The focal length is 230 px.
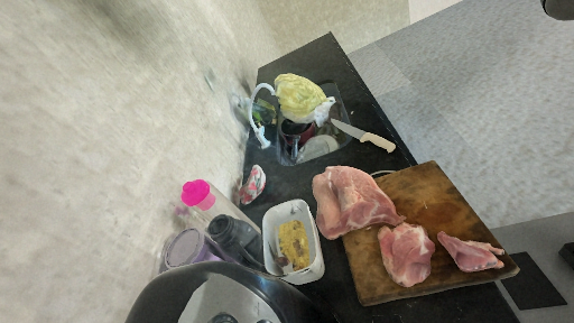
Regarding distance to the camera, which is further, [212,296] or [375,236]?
[375,236]

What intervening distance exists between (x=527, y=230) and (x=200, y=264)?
1.393m

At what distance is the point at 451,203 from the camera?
533 mm

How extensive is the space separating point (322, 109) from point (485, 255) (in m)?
0.802

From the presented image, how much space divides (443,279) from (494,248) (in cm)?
11.4

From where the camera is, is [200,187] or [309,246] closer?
[200,187]

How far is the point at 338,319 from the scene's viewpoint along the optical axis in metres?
0.503

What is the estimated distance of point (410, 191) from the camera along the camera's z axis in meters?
0.593

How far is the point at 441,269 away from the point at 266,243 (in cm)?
37.9

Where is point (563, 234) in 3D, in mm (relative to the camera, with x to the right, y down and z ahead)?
(1163, 309, 970)

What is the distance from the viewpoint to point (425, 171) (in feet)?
2.007

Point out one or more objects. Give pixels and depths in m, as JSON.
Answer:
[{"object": "wooden cutting board", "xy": [408, 185], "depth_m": 0.605}, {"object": "pink pork slab", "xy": [400, 247], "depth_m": 0.495}, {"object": "large pork joint", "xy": [342, 202], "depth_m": 0.586}, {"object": "green plastic bag", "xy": [262, 112], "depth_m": 1.138}, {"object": "long meat chunk", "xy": [481, 251], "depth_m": 0.421}, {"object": "yellow food", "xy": [292, 249], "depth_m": 0.572}]

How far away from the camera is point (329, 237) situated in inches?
23.23

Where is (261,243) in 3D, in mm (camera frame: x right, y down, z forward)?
(-64, 208, 581)

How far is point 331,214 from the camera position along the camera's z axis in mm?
584

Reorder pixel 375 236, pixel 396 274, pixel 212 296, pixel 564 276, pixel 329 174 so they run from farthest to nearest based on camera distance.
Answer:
pixel 564 276 → pixel 329 174 → pixel 375 236 → pixel 396 274 → pixel 212 296

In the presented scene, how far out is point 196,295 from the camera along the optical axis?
1.005 ft

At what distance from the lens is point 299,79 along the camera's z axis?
3.635 feet
